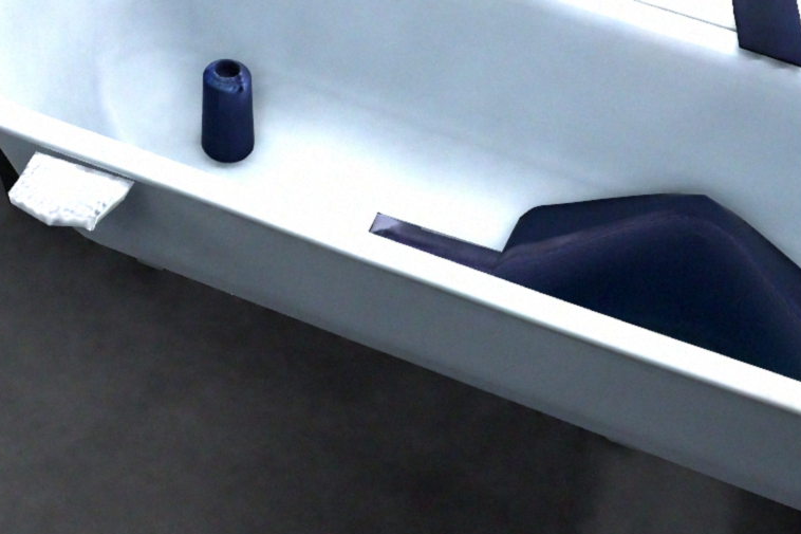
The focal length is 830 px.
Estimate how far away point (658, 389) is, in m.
0.566
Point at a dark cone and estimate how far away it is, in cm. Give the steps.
Location: (223, 89)
Opposite edges: (227, 59), (227, 162)
Size in the image = 162 − 59 = 103 px
Actual size ≈ 10.5 cm
Depth = focal length × actual size ÷ size in the image = 830 × 10.5 ÷ 103 = 84.6 cm
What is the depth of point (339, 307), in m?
0.650
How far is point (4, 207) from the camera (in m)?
1.366
